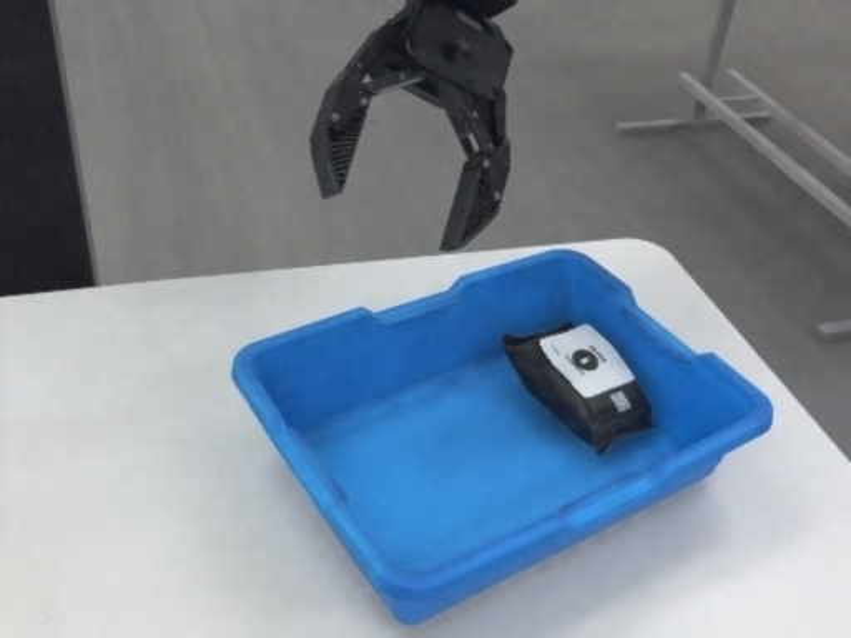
To grasp the black packet, the gripper must open about 7.5 centimetres.
Along the camera's viewing axis, the black packet is 72.9 centimetres out.
The direct distance between the blue bin at (384,416) and the black packet at (610,397) works out to 17.3 centimetres.
